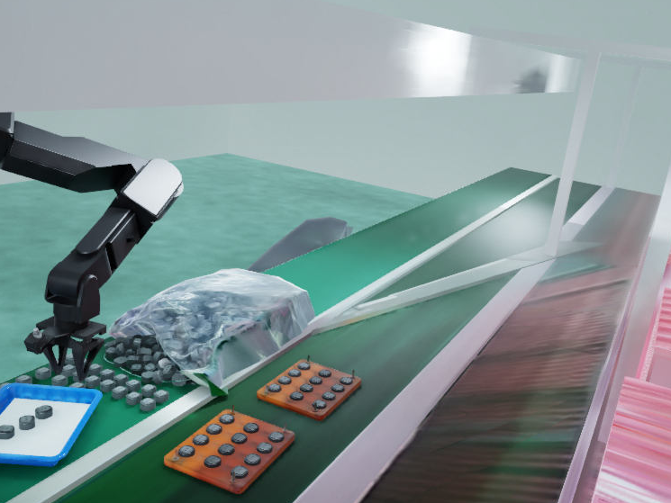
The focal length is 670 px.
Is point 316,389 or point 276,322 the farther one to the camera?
point 276,322

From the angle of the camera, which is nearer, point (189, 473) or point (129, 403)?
point (189, 473)

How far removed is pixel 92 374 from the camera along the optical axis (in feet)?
4.401

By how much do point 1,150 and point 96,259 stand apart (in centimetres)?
27.2

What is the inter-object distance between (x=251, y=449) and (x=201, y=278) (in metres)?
0.513

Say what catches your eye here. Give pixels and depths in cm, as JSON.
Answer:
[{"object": "orange fixture", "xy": [304, 408], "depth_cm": 130.5}]

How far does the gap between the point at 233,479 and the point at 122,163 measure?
26.54 inches

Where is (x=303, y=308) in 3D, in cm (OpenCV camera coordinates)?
(-8.0, 14.1, 166.7)

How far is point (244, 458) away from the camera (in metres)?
1.127

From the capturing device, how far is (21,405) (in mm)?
1213

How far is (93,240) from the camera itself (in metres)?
1.223

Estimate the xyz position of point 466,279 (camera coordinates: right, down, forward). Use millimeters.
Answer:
(422, 91, 2161)

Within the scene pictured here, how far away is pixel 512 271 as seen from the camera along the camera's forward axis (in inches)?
91.14

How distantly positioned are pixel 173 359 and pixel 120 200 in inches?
12.94

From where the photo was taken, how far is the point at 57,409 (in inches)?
47.69

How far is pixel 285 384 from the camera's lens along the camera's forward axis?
54.65 inches

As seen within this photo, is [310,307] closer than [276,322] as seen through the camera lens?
No

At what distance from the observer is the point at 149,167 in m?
1.382
